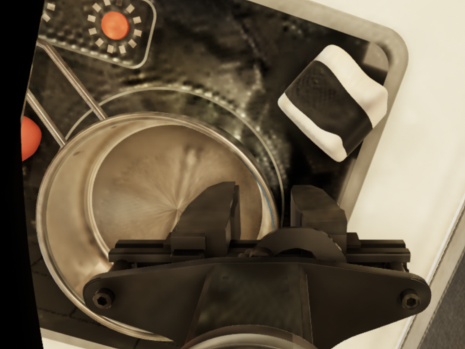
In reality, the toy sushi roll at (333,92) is 36 mm wide.
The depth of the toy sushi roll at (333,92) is 162 mm.
